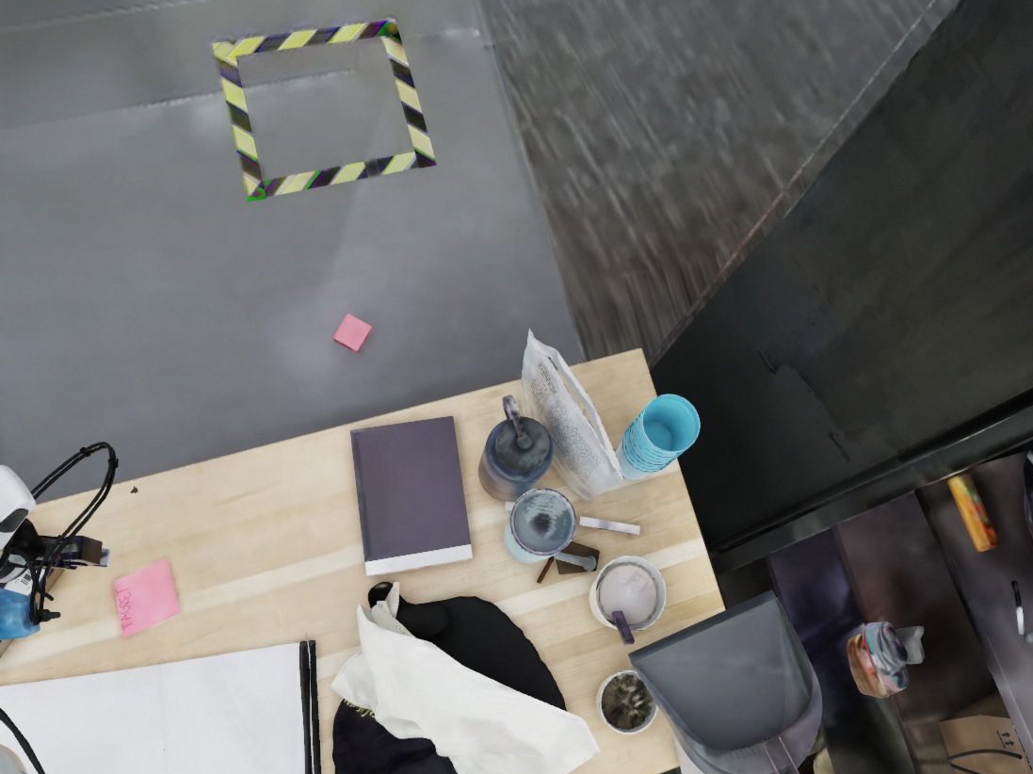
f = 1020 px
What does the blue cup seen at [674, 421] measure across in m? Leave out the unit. 0.08
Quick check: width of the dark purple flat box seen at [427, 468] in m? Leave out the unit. 0.15
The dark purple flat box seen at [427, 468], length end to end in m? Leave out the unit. 0.21
